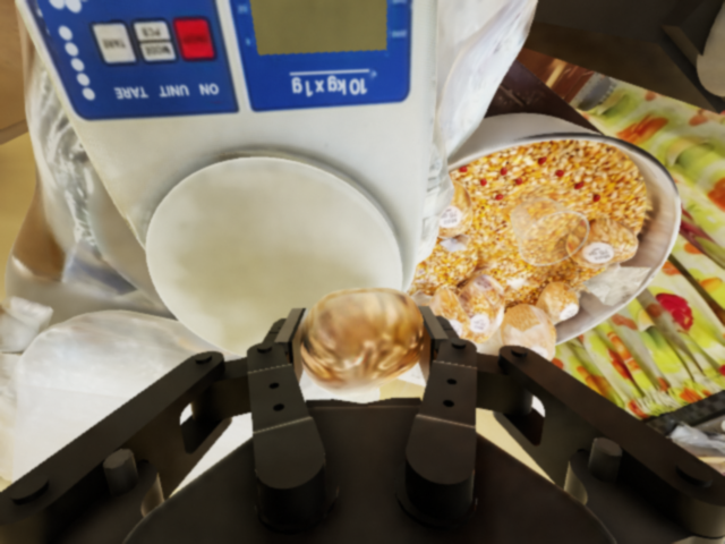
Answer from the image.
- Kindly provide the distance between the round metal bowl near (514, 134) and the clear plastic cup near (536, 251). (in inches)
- ~6.5 inches
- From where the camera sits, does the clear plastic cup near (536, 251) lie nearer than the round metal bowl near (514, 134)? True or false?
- false
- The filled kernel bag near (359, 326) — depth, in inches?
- ~4.6 inches
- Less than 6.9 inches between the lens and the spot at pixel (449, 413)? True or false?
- true
